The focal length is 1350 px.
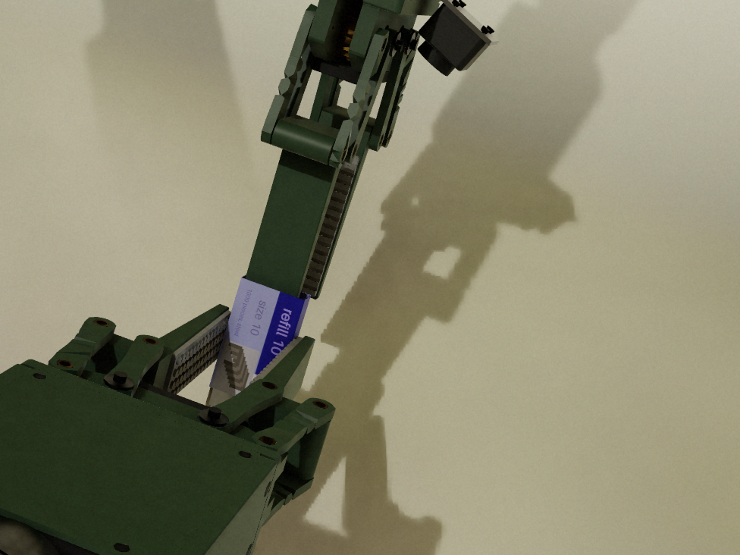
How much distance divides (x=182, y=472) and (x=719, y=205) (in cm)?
42.7

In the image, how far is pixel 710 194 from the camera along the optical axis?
73.9cm

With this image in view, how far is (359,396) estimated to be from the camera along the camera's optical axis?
679 millimetres

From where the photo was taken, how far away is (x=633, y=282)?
71.3 centimetres

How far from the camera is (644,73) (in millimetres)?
772

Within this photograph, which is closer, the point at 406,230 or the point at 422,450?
the point at 422,450

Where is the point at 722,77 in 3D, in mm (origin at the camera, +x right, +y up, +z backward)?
(203, 115, -773)

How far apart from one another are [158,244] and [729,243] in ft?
1.00

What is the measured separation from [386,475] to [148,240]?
0.18 metres

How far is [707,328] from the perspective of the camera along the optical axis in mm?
703

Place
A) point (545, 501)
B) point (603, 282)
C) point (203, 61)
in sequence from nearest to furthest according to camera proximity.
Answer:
1. point (545, 501)
2. point (603, 282)
3. point (203, 61)

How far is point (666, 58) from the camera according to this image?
77.7 cm

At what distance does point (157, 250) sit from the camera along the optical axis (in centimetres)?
71.0

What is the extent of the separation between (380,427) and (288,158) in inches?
7.06

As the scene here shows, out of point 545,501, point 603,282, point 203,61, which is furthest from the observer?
point 203,61

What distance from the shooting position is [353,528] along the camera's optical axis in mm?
649

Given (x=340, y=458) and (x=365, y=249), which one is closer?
(x=340, y=458)

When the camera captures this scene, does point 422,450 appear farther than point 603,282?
No

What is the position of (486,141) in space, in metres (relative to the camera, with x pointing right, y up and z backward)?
(0.065, 0.076, -0.748)

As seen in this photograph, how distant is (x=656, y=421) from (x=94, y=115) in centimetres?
34.5

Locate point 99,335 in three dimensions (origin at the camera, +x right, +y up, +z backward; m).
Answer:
(-0.098, -0.021, -0.491)

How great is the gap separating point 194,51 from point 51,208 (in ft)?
0.41

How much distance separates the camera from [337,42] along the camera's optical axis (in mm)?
544
